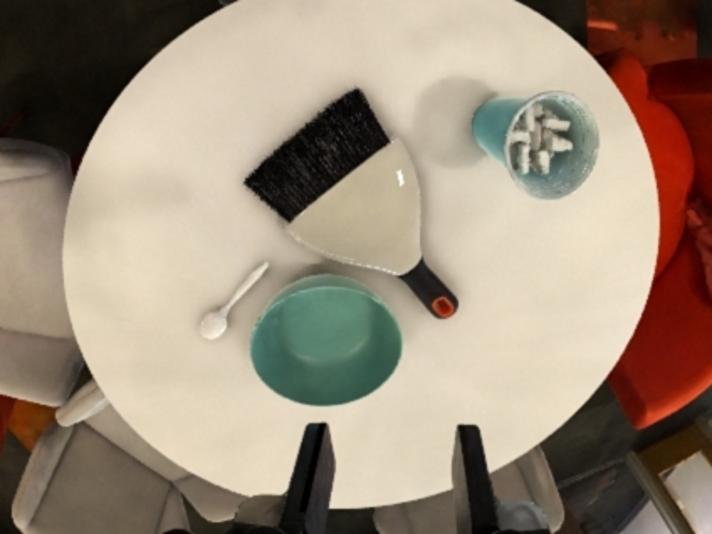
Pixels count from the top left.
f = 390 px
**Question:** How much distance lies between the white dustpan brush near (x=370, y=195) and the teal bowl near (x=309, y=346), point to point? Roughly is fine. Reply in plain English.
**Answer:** It comes to 9in.

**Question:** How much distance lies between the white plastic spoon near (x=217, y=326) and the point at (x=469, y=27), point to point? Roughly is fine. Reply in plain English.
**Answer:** It comes to 17in.

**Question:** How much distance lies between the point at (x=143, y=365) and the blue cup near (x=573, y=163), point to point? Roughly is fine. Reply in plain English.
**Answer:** It comes to 23in.

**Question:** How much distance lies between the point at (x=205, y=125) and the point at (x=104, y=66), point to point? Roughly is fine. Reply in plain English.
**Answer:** It comes to 36in.

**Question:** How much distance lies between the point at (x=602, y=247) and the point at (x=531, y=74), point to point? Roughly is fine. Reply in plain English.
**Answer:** It comes to 11in.

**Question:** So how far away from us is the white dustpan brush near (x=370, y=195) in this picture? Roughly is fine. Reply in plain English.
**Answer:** The camera is 15in from the white dustpan brush near (x=370, y=195).

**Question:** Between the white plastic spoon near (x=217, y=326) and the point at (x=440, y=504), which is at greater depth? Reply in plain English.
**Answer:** The point at (x=440, y=504) is further away.

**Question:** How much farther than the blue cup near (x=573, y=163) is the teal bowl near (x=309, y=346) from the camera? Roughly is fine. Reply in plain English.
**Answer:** The gap is 7in.

